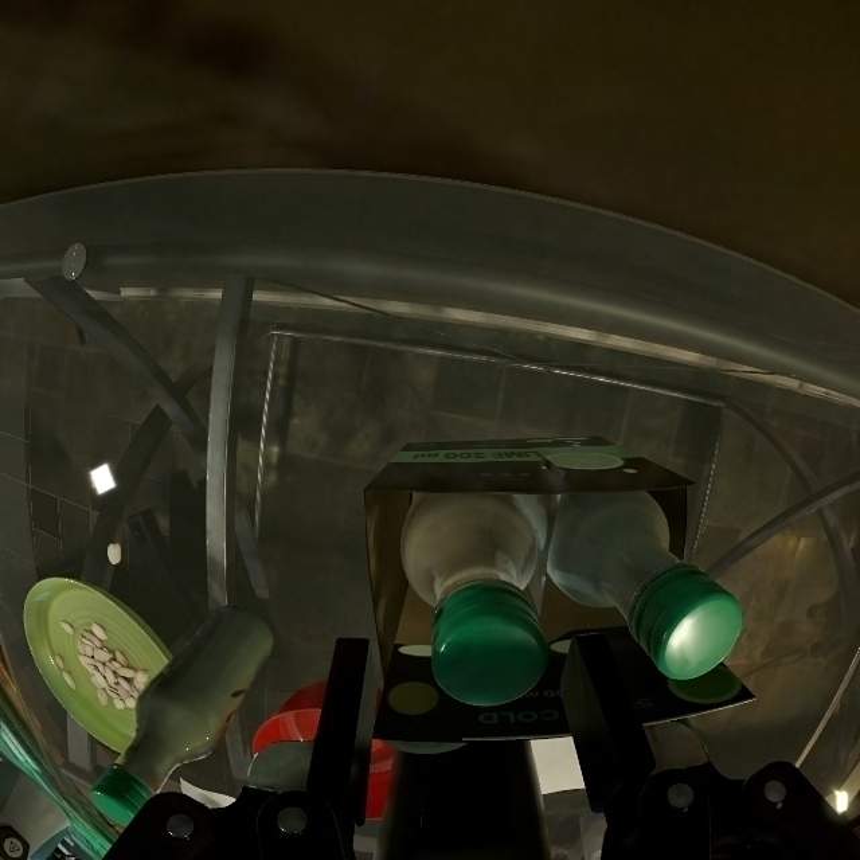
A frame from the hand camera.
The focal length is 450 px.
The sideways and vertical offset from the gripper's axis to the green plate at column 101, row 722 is 31.7 cm to the left and 27.1 cm down.
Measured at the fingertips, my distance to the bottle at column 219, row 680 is 17.1 cm.
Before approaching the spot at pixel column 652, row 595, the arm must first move 4.5 cm to the right and 1.0 cm up.
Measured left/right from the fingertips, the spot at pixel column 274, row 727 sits 11.7 cm to the left.
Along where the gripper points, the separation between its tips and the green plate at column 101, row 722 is 8.3 cm.
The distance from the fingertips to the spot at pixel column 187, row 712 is 16.0 cm.
